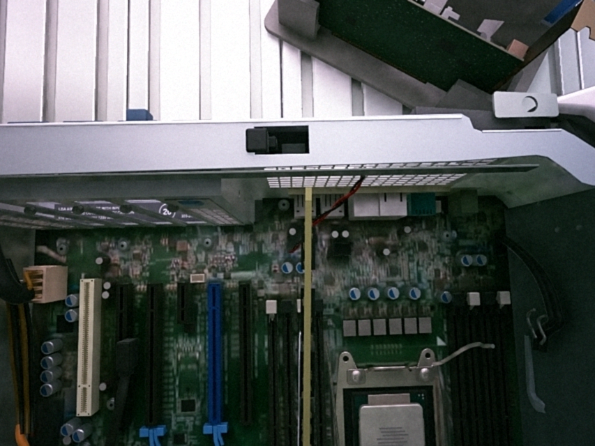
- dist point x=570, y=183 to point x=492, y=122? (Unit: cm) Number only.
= 9.8
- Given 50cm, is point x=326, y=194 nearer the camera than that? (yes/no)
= Yes
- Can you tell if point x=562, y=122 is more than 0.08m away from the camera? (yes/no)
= Yes
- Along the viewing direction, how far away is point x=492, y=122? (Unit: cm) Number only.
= 15.6
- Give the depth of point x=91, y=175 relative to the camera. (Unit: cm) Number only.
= 14.2
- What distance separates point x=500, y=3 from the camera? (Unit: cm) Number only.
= 26.4
